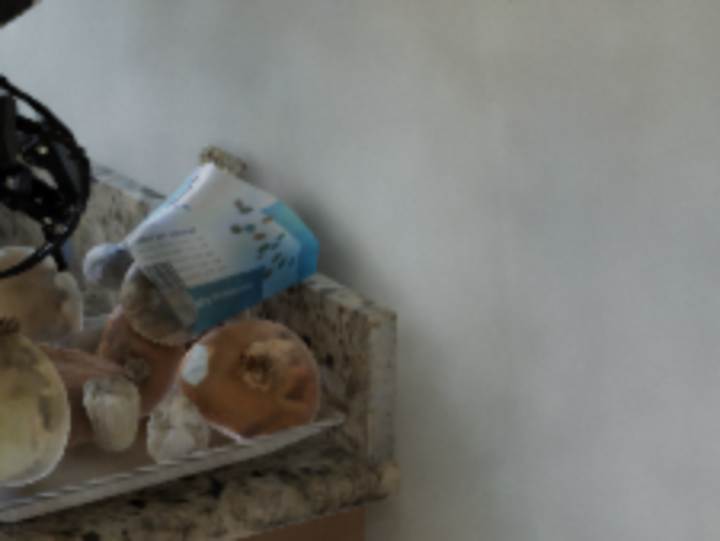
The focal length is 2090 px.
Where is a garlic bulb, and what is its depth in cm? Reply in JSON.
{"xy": [104, 404], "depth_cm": 133.3}
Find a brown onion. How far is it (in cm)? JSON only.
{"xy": [264, 372], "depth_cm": 133.4}
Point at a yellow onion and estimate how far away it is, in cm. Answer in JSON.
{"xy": [20, 430], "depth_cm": 126.1}
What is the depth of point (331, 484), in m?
1.36
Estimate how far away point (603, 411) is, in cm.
120.1
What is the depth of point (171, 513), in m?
1.30
